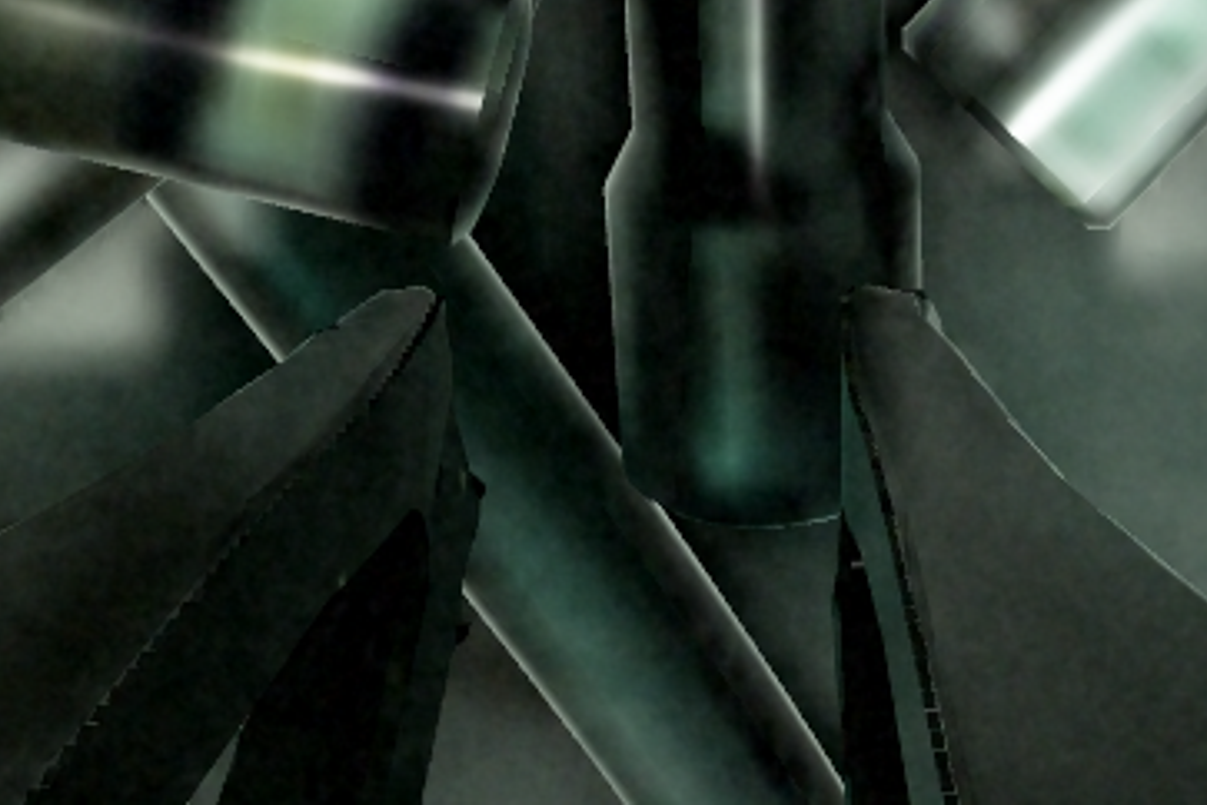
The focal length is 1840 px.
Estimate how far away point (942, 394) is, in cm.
9.2
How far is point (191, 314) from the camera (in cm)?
12.9
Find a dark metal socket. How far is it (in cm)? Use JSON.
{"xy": [749, 251], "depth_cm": 11.6}
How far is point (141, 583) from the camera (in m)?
0.069
